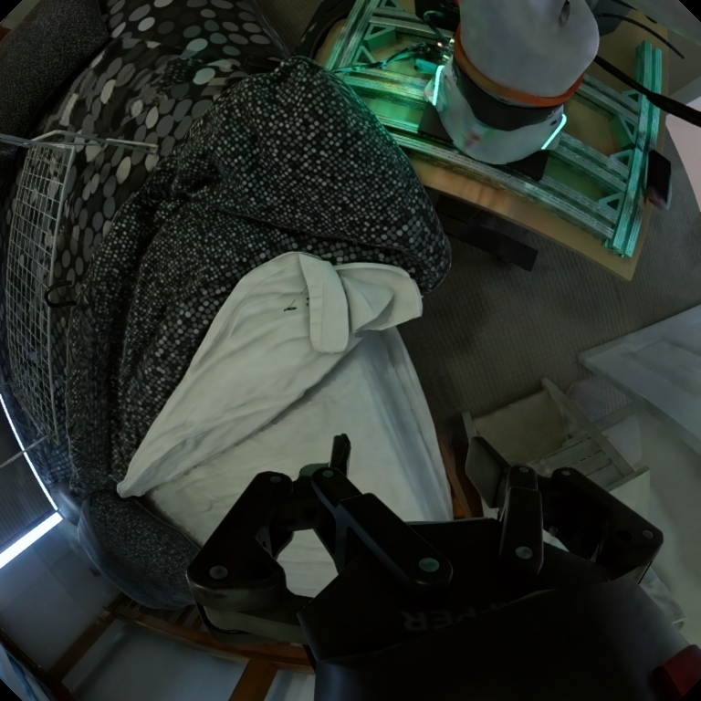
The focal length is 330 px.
The picture puts the wire shelf rack at pixel (48, 437) at a depth of 460 mm.
The estimated depth of the surface at (262, 293) from the camera is 451 mm.
Measured in 3D, the distance from the surface at (147, 549) to the wire shelf rack at pixel (48, 437) is 359 mm.
The dark speckled pillow at pixel (125, 549) is at a depth of 588 mm.
The camera sees the dark speckled duvet at pixel (239, 181) at a depth of 353 mm.
The distance between the lens and the white bedsheet at pixel (253, 371) is 466 mm.
Measured in 3D, the distance from the white bedsheet at pixel (253, 371) to the dark speckled pillow at pixel (125, 549) is 645 mm.
